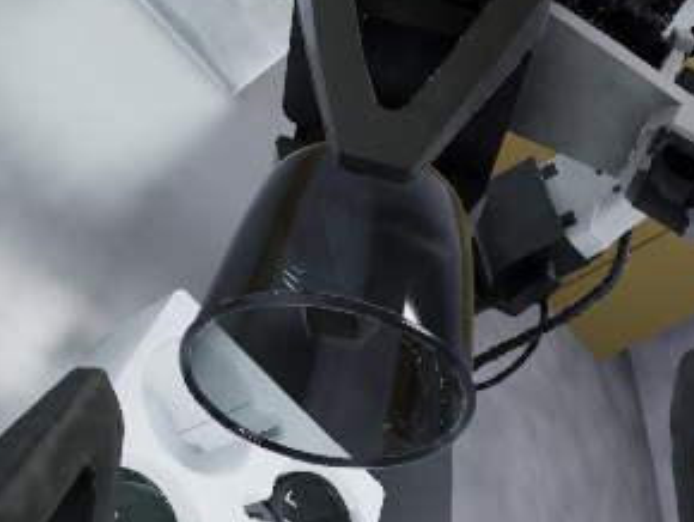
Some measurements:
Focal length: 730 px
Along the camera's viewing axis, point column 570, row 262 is forty-nine centimetres out.
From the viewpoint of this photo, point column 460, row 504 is one hundred ninety-four centimetres away.
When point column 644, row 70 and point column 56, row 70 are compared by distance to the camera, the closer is point column 644, row 70.
